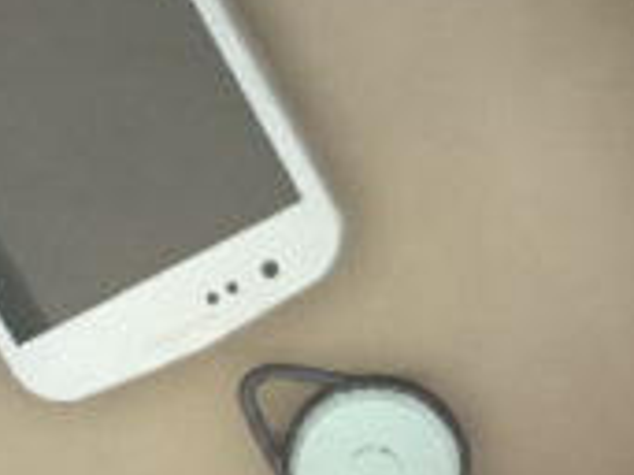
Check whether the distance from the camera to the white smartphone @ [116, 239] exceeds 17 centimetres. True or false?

true

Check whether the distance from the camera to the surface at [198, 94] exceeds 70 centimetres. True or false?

false

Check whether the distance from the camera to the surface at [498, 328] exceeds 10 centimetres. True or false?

true

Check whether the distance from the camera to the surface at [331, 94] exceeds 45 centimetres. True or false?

false

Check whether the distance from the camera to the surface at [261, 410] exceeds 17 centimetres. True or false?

true

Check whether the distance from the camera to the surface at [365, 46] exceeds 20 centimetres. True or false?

true

